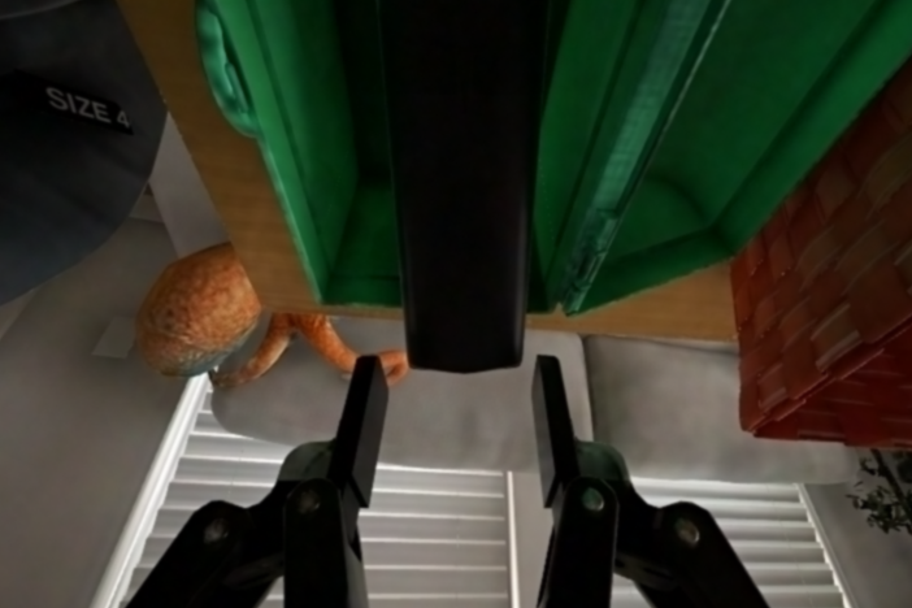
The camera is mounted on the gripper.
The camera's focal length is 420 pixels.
Q1. Distance of the surface at column 848, row 156 from the gripper fingertips (cm)? Roughly is fine. Number only.
A1. 13

Q2. Does the surface at column 607, row 328 lie on the left-hand or right-hand side of the gripper?
A2. right

Q3. Does the surface at column 13, row 274 appear on the left or right relative to the tool tip?
A3. left

Q4. In the approach direction, what's the distance between the fingertips and the surface at column 607, row 328 (cm)? Roughly is fine. Number only.
A4. 9

